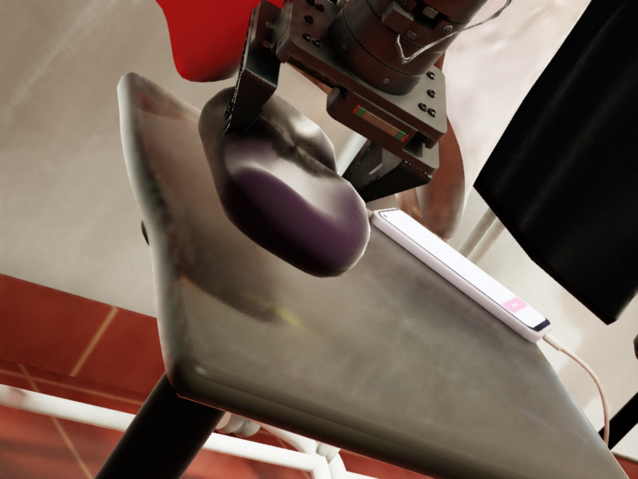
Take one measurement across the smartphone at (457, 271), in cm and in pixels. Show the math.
Actual span ≈ 16.2 cm
Endpoints: (376, 210), (543, 335)
Apparent span = √((543 - 376)² + (335 - 210)²) = 209 px
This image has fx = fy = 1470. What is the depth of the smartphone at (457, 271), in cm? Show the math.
Depth = focal length × actual span / apparent span = 1470 × 16.2 / 209 = 113.9 cm
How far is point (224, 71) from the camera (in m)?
1.043
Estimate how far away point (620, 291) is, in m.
1.521
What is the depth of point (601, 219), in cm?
144.7
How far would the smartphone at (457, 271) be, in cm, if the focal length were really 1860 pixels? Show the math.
Depth = focal length × actual span / apparent span = 1860 × 16.2 / 209 = 144.2 cm
